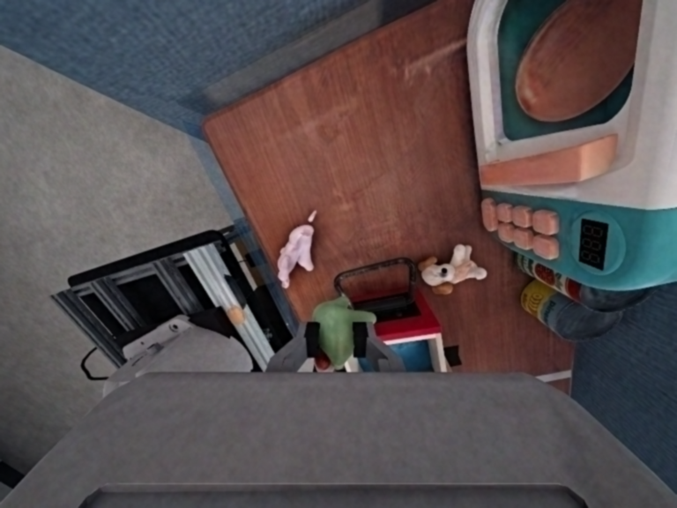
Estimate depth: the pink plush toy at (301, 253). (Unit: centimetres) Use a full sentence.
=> Seen from the camera, the pink plush toy at (301, 253) lies at a depth of 25.6 centimeters.
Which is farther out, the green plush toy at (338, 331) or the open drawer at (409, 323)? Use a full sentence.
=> Of the green plush toy at (338, 331) and the open drawer at (409, 323), the more distant from the viewpoint is the open drawer.
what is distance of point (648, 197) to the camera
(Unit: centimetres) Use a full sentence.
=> From the viewpoint of this photo, point (648, 197) is 9.3 centimeters away.
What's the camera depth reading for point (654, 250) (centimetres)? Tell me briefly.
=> The camera is separated from point (654, 250) by 9.9 centimeters.
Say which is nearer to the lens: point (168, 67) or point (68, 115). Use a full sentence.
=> In the comparison between point (168, 67) and point (68, 115), the closer to the camera is point (168, 67).
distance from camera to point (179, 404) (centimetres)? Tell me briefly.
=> The distance between the lens and point (179, 404) is 8.0 centimeters.
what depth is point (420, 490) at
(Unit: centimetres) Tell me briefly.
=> Along the camera's viewing axis, point (420, 490) is 6.0 centimeters out.
